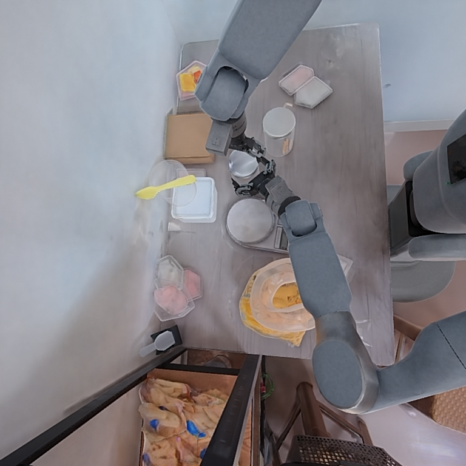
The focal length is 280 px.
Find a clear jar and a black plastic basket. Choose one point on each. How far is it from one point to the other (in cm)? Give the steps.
Clear jar: pixel (282, 144), depth ≈ 83.0 cm
Black plastic basket: pixel (290, 459), depth ≈ 79.3 cm
Gap in the image plane ≈ 90.9 cm
Depth gap = 83.0 - 79.3 = 3.7 cm
Distance = sqrt(gap in the image plane^2 + depth gap^2) = sqrt(90.9^2 + 3.7^2) = 91.0 cm
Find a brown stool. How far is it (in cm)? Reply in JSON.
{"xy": [315, 429], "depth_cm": 107.0}
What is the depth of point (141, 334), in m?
0.795
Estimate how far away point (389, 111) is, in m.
1.440
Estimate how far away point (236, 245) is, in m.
0.886
